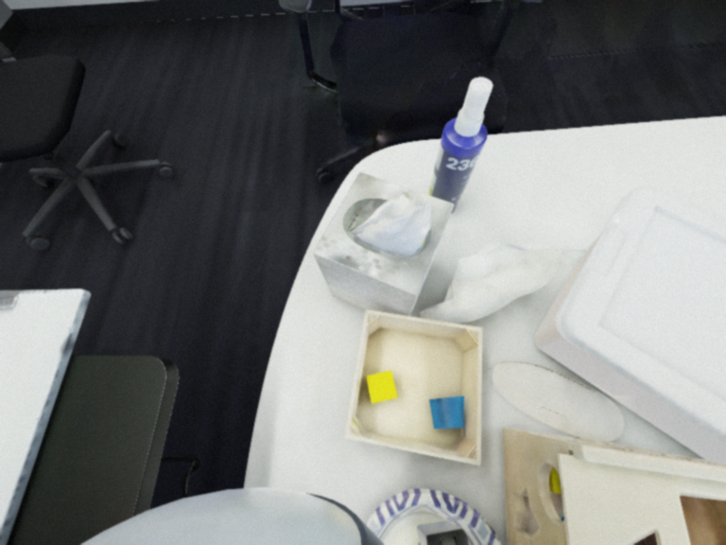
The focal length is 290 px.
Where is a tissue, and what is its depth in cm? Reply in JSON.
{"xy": [394, 225], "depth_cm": 21.8}
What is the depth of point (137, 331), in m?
1.179
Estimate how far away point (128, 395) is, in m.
0.229
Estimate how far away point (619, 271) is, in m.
0.279
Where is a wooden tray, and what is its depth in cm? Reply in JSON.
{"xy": [426, 349], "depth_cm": 37.4}
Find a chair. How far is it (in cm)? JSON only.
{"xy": [45, 97], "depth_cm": 99.8}
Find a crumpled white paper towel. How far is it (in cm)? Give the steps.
Location: (530, 269)
Endpoints: (482, 247), (513, 299)
Size in pixels = √((513 - 482)² + (299 - 247)²) = 61 px
Actual size ≈ 6.8 cm
Depth = focal length × actual size / size in pixels = 290 × 6.8 / 61 = 32.3 cm
